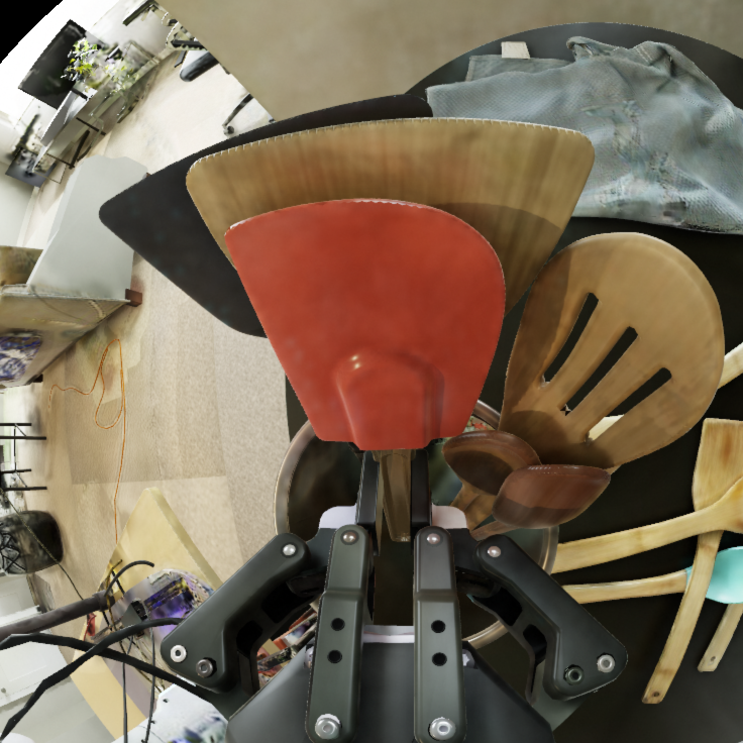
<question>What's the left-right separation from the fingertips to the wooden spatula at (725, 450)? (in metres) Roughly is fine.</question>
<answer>0.29 meters right</answer>
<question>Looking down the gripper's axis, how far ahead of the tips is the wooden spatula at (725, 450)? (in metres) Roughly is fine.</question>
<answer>0.07 meters</answer>
